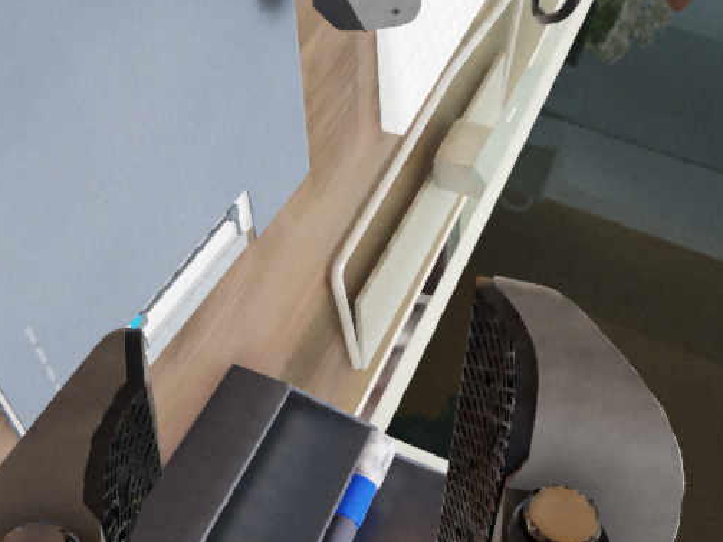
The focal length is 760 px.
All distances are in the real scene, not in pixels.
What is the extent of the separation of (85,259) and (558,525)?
0.869ft

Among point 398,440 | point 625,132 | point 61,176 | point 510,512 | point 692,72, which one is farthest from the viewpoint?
point 692,72

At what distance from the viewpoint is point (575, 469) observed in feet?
0.283

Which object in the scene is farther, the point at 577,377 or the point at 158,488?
the point at 158,488

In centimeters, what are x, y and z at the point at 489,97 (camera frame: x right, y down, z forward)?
(14.9, -20.2, 88.8)

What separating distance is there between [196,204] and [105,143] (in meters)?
0.078

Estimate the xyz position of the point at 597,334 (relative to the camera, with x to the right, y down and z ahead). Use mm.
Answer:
(29, 8, 94)

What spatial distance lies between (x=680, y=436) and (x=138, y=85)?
404 mm

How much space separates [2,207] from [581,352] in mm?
225

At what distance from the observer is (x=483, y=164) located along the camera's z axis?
2.198 ft

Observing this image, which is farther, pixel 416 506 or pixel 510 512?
pixel 416 506

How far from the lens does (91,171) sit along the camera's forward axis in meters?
0.294

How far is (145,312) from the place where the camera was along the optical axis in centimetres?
36.1

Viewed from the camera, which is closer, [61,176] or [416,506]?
[61,176]

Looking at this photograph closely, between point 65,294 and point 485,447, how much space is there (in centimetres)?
23.5

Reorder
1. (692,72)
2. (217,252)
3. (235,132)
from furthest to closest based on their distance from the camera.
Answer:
(692,72), (217,252), (235,132)

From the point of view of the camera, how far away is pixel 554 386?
0.087 metres

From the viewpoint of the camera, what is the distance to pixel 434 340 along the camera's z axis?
0.552 metres

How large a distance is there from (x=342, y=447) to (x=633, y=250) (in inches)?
11.87

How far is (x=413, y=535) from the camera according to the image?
1.452 ft

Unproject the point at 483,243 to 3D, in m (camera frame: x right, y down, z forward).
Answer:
(0.098, -0.022, 0.613)

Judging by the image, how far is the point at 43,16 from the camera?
251 millimetres

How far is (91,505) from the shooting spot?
0.095 metres
